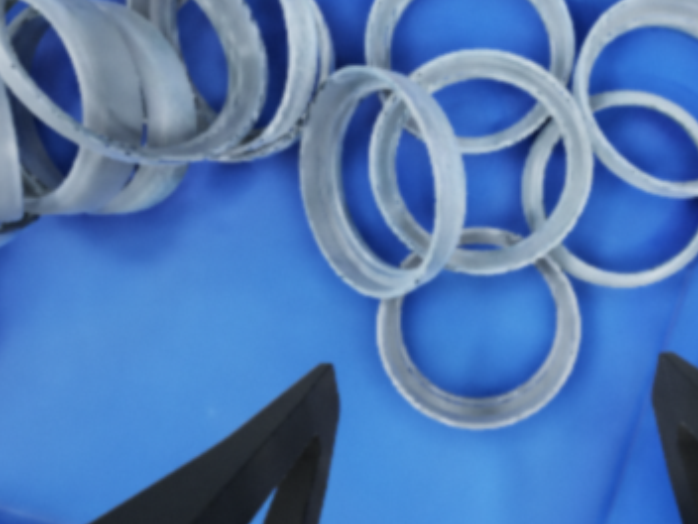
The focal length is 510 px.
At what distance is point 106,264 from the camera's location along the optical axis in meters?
0.187

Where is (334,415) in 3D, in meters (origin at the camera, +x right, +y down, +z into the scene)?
(0.000, 0.033, 0.121)

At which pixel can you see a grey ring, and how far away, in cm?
[512, 401], 15.3 cm

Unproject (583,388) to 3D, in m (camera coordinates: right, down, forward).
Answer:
(0.077, 0.040, 0.152)

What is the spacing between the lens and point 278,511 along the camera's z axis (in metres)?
0.107

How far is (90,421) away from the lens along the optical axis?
7.67 inches

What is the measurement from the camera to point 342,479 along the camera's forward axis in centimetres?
17.6

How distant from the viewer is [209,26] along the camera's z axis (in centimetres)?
16.8

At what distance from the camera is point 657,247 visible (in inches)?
5.52

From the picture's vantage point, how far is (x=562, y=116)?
0.420 ft

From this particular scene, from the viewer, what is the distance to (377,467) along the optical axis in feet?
0.567

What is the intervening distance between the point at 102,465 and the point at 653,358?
0.585ft

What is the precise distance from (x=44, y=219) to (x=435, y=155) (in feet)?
0.440
